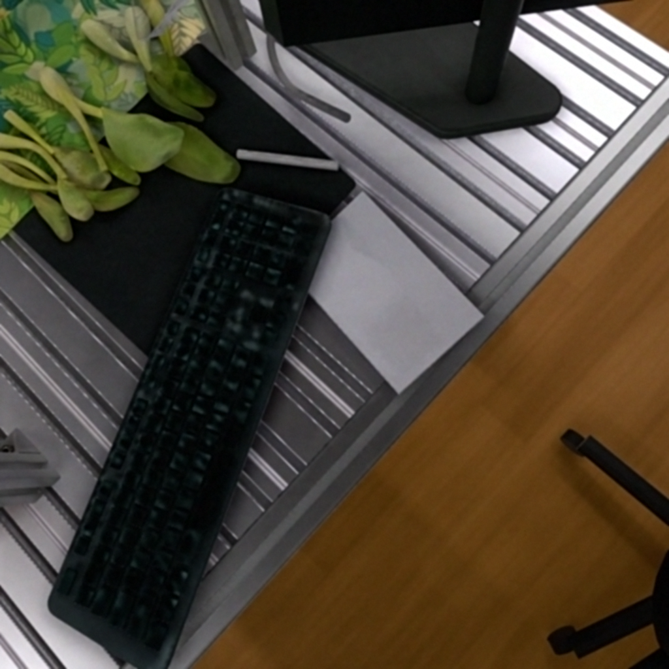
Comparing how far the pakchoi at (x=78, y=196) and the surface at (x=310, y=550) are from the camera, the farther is the surface at (x=310, y=550).
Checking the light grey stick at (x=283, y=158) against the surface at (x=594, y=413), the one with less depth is the light grey stick at (x=283, y=158).
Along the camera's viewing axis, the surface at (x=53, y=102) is 56.7 cm out.
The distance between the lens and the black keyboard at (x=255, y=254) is 48.4 cm.
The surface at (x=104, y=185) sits 53.6 cm from the camera.
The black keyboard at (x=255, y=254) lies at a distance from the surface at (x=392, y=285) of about 11.9 cm.
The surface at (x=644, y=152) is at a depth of 50.0 cm.
